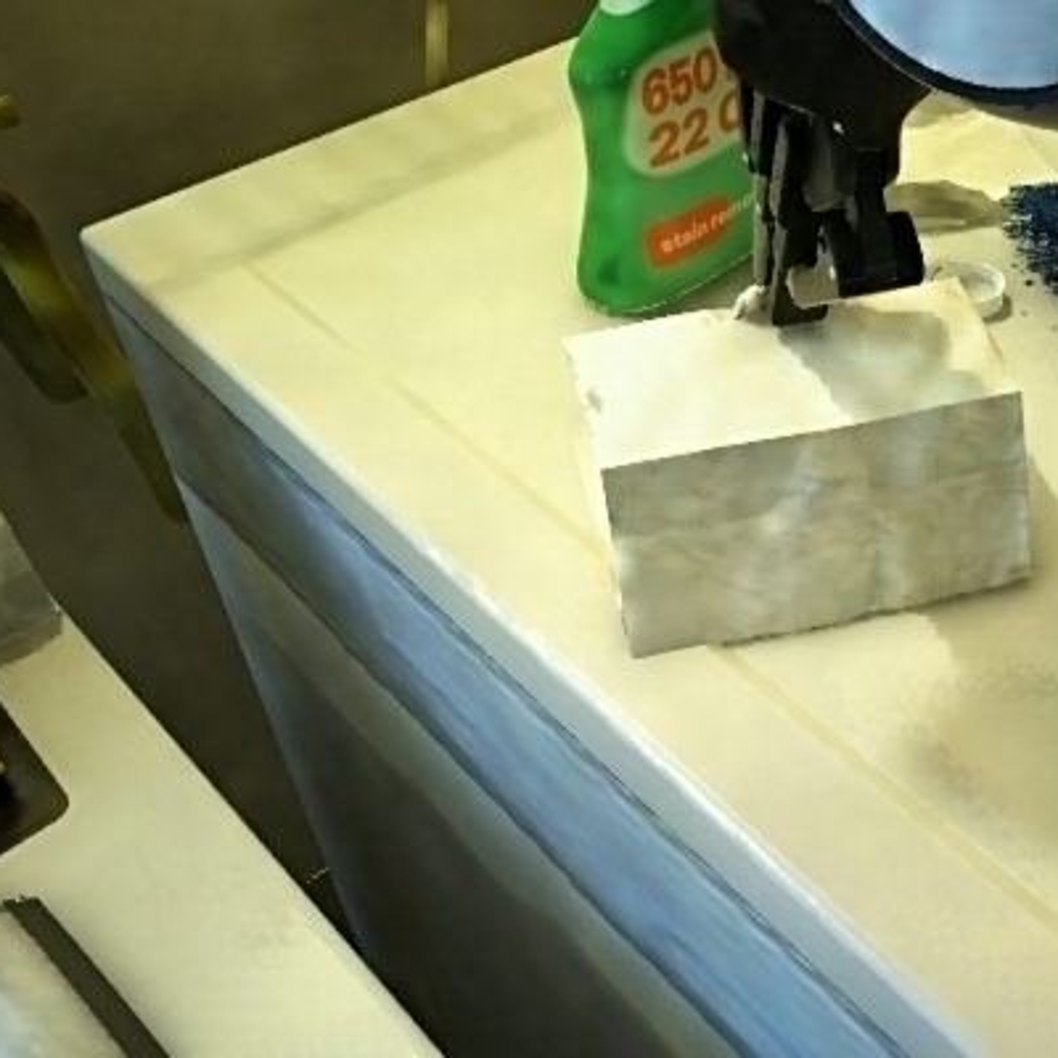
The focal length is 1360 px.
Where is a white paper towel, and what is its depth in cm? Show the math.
Pixel: (882, 503)
Edge pixels: (590, 499), (1023, 403)
Apparent span = √((1023 - 590)² + (499 - 403)²) = 444 px
Actual span ≈ 17.1 cm
Depth = focal length × actual span / apparent span = 1360 × 17.1 / 444 = 52.4 cm
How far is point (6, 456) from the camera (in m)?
1.061
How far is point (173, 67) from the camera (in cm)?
99.5
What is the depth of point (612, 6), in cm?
55.5
